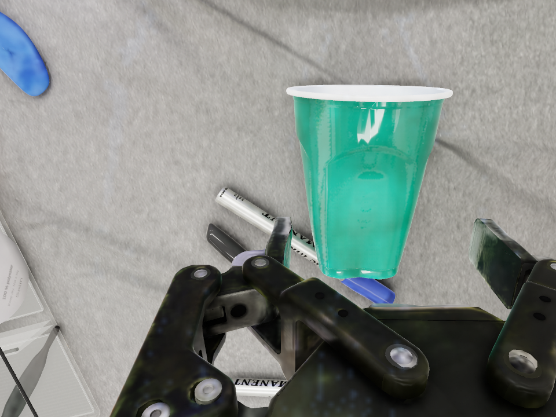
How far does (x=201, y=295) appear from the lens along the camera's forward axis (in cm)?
10.2

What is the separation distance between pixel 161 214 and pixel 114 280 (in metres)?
0.072

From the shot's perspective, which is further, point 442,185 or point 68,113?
point 68,113

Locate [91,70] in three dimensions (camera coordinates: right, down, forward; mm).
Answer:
(-136, -102, 268)

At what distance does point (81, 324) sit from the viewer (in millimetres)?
320

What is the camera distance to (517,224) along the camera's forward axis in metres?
0.257

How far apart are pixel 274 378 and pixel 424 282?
0.160 meters

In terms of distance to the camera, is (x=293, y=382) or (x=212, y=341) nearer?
(x=293, y=382)

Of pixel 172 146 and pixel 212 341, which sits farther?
pixel 172 146

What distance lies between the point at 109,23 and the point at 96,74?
0.037 metres

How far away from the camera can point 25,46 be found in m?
0.265

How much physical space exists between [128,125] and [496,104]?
278mm

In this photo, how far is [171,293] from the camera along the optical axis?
0.334ft

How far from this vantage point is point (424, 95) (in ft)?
0.533

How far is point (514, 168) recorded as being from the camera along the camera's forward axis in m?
0.247

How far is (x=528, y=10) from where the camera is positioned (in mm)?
224

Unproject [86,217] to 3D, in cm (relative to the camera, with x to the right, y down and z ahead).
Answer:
(-15.5, 0.7, 29.8)
